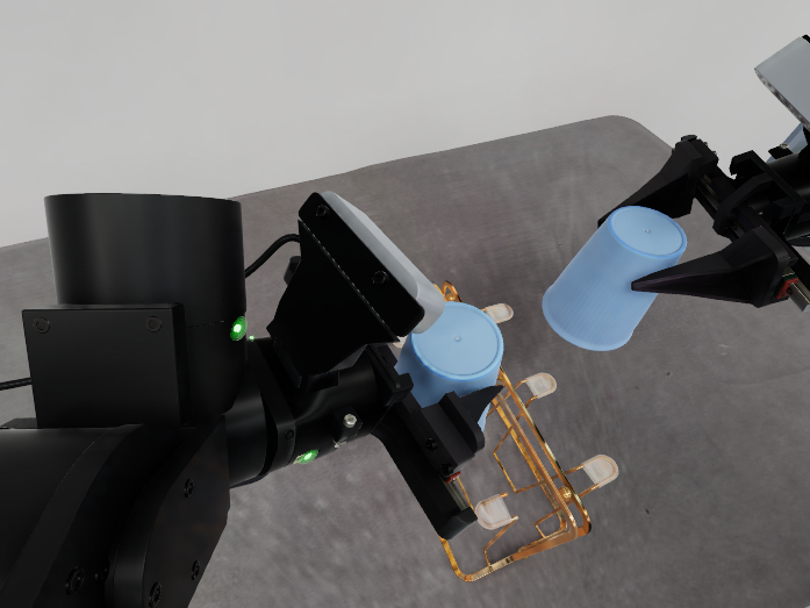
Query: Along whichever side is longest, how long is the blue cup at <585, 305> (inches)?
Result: roughly 5.0 inches
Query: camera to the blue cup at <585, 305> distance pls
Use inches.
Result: roughly 14.1 inches
